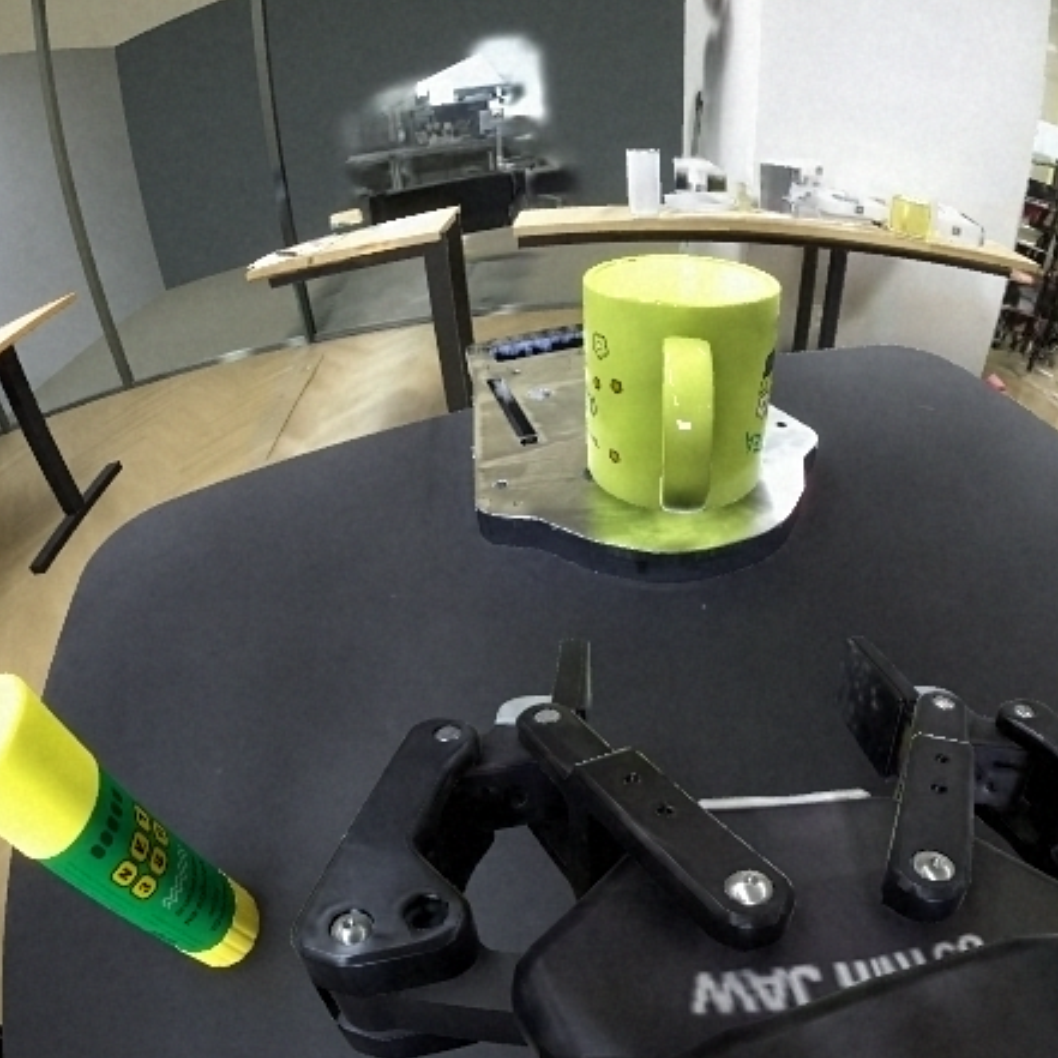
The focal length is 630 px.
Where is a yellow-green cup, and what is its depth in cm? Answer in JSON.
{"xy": [675, 428], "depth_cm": 20.7}
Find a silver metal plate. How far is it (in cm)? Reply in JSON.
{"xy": [548, 483], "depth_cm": 29.2}
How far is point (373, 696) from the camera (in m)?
0.227
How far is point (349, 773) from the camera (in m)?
0.203
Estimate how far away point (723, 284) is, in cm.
23.2
